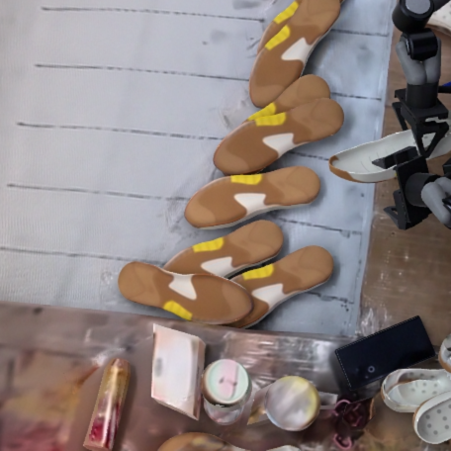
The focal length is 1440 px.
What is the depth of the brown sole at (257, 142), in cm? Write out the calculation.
Real size ≈ 26.9 cm
Edges: (213, 164), (339, 104)
Size in the image = √((339 − 213)² + (164 − 104)²) = 140 px
Distance = focal length × real size / size in the image = 1440 × 26.9 / 140 = 276.7 cm
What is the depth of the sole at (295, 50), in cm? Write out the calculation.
Real size ≈ 8.1 cm
Edges: (276, 34), (307, 60)
Size in the image = √((307 − 276)² + (60 − 34)²) = 40 px
Distance = focal length × real size / size in the image = 1440 × 8.1 / 40 = 291.6 cm
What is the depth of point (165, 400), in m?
2.56
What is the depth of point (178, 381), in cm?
257.1
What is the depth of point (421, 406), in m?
2.56
